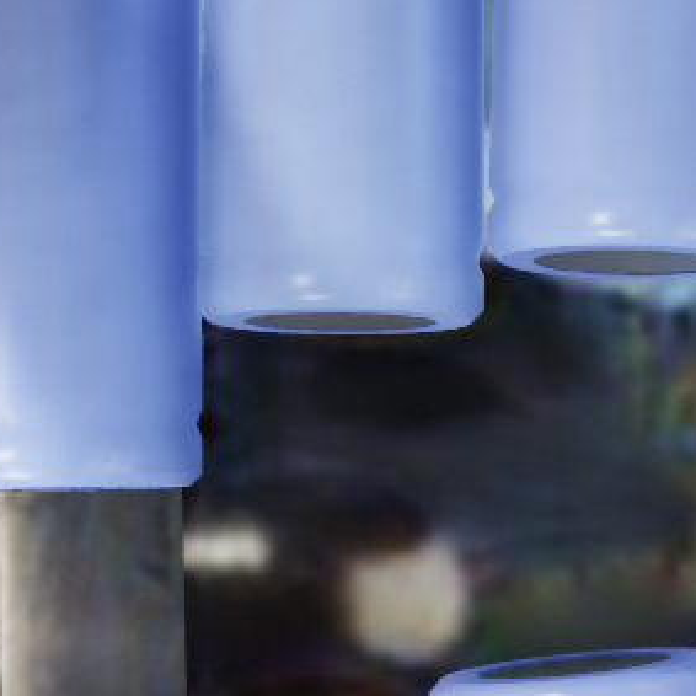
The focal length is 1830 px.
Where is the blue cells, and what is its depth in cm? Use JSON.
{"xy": [296, 168], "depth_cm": 11.1}
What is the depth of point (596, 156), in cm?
11.2
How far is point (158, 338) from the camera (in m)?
0.11
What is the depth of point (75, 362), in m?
0.11
